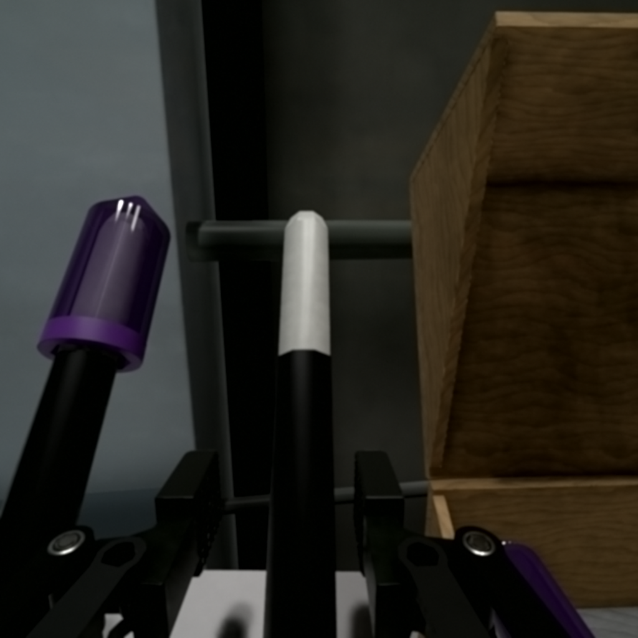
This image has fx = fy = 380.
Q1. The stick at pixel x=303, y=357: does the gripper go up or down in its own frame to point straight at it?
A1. up

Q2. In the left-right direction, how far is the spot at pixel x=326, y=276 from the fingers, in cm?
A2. 1.0 centimeters right

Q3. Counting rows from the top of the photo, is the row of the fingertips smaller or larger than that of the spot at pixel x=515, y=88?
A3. larger

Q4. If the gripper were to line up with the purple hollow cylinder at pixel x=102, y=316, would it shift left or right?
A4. left

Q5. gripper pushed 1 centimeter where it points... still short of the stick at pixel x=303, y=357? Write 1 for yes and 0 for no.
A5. 1

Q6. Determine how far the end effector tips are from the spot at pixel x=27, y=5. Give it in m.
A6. around 0.410 meters

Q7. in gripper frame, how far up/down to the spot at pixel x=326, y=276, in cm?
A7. 4.5 centimeters up

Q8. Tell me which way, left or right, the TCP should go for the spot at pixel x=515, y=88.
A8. right

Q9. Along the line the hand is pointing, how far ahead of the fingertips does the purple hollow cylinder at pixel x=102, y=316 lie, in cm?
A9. around 3.1 centimeters

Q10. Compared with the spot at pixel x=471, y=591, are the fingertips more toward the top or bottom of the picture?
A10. top

